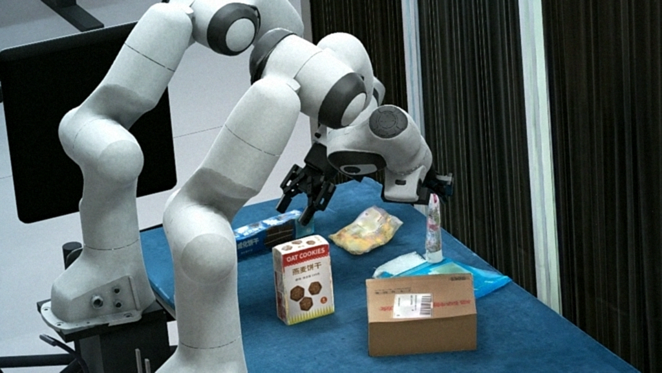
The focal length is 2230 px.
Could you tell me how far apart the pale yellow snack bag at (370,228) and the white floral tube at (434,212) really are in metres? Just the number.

0.21

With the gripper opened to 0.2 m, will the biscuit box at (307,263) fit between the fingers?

yep

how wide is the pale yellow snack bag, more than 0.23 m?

nope

